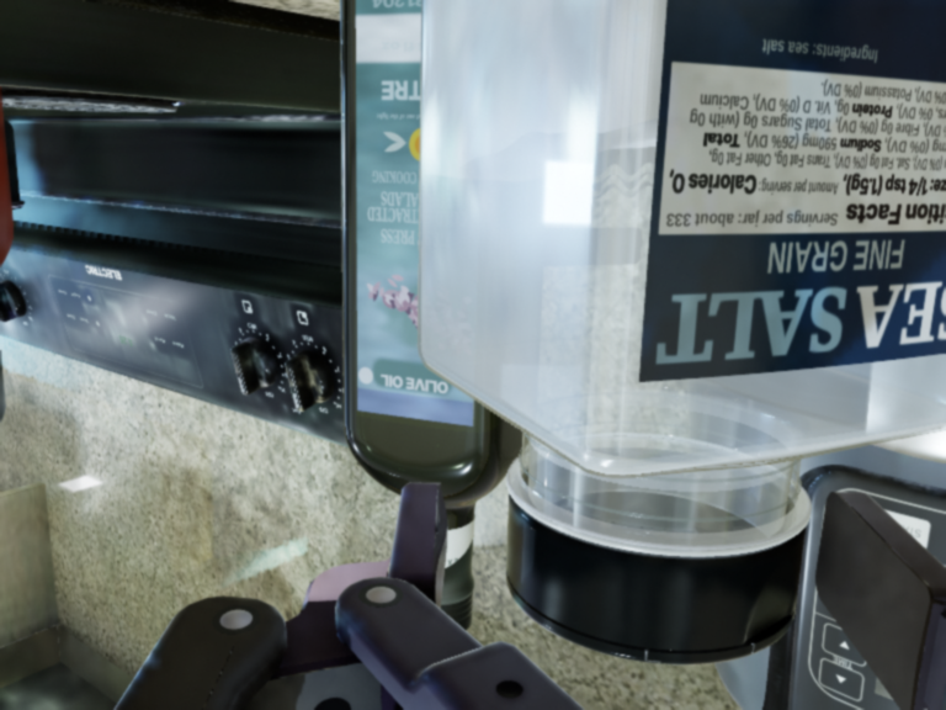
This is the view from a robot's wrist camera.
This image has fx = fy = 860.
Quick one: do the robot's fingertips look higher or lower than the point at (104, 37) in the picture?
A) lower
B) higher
A) lower
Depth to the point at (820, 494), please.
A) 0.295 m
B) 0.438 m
A) 0.295 m
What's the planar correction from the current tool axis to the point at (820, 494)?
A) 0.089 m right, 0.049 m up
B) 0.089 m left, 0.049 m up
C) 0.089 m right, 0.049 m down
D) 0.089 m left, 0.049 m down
C) 0.089 m right, 0.049 m down
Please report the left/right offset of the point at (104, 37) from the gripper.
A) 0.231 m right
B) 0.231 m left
B) 0.231 m left
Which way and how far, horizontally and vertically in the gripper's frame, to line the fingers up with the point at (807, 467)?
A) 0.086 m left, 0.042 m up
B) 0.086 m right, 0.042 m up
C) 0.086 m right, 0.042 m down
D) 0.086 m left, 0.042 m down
C) 0.086 m right, 0.042 m down
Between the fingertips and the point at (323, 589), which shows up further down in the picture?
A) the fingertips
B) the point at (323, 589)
B) the point at (323, 589)
